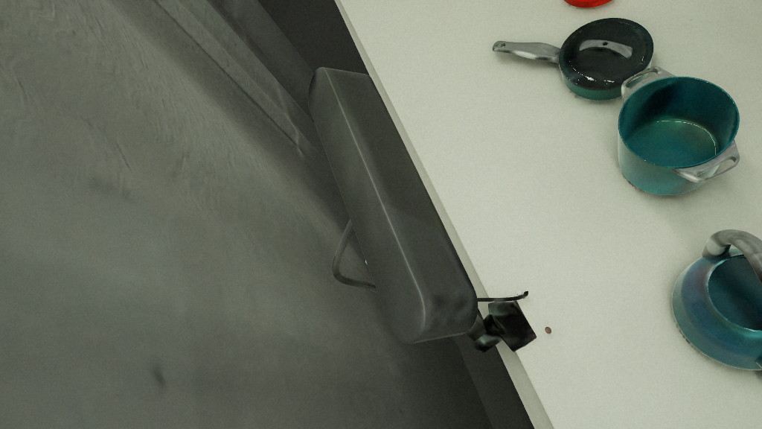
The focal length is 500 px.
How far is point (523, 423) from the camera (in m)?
1.262
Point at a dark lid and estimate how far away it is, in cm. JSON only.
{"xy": [617, 45], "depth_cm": 64.0}
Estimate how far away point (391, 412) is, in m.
0.659
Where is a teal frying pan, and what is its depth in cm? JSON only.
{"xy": [541, 54], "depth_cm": 70.2}
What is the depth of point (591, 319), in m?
0.572
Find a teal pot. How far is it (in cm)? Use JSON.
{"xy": [667, 134], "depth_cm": 61.8}
